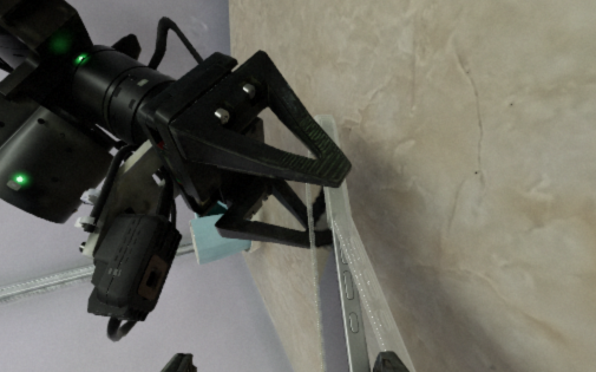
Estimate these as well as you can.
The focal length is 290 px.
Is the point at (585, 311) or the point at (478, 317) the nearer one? the point at (585, 311)
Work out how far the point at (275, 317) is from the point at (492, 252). approximately 499 mm
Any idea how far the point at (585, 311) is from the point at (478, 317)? approximately 54 mm
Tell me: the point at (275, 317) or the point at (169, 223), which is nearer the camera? the point at (169, 223)
